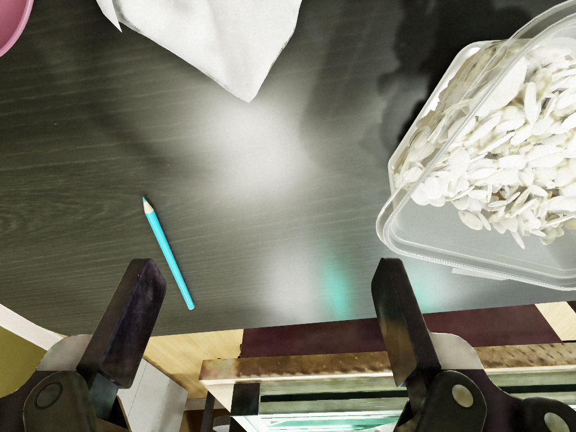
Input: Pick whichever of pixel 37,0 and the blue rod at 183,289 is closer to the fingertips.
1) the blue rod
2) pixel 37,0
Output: 2) pixel 37,0
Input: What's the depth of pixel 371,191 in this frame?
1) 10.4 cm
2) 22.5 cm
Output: 2) 22.5 cm
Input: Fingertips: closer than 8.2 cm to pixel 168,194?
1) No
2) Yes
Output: 1) No
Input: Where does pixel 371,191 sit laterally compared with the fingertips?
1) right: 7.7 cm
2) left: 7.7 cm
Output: 1) right: 7.7 cm
